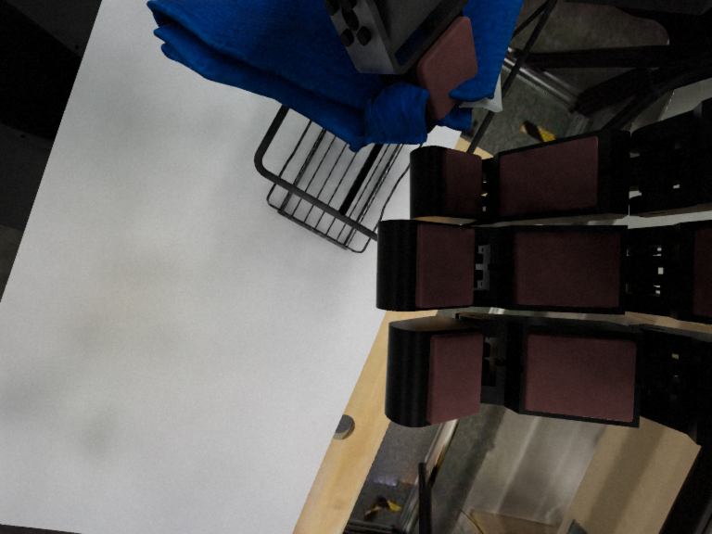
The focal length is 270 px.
[INFO] range the wire rack @ 373,155 to the surface at 132,320 (cm): 42.3
[INFO] the wire rack @ 373,155 depth (from camera) (cm): 15.7
[INFO] the surface at 497,116 depth (cm): 109.2
[INFO] extra depth of the surface at 529,124 over the surface at 298,125 (cm): 73.2
[INFO] the surface at 257,375 z-depth (cm): 42.9
[INFO] the surface at 19,440 camera distance (cm): 37.9
